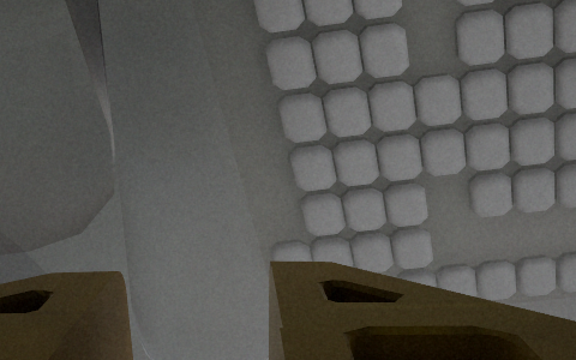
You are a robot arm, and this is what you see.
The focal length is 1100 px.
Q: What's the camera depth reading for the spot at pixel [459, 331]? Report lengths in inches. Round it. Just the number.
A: 3
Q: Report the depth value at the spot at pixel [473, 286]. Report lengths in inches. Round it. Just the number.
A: 8
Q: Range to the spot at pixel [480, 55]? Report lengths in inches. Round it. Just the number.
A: 7
